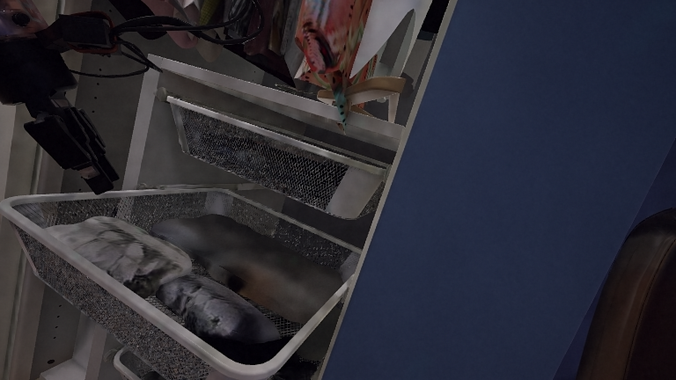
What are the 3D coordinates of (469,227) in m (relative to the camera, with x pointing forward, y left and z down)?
(0.196, -0.089, 0.025)

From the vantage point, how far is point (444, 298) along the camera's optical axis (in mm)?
204

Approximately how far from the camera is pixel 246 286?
18.63 inches

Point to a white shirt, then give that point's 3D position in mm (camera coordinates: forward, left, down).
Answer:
(380, 25), at (274, -40, -156)

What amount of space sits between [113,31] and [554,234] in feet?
1.524

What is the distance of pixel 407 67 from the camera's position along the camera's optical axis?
613 mm

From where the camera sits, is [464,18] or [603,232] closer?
[603,232]

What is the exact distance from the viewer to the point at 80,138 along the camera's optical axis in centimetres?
35.1

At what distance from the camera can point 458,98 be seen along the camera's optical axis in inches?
7.70

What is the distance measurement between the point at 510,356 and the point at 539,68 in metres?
0.186

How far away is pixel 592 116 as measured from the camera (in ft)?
0.559

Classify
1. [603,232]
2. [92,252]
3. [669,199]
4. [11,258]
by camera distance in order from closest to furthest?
[603,232]
[92,252]
[11,258]
[669,199]

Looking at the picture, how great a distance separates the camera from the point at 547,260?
7.15 inches

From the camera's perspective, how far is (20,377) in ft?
2.216

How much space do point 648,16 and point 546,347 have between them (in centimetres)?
20.2

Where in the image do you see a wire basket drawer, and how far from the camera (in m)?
(359,181), 0.416 m

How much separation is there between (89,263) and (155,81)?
362mm

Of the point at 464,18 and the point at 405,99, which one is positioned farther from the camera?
the point at 405,99

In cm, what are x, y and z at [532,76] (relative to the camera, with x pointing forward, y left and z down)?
(18.0, -12.1, -7.0)
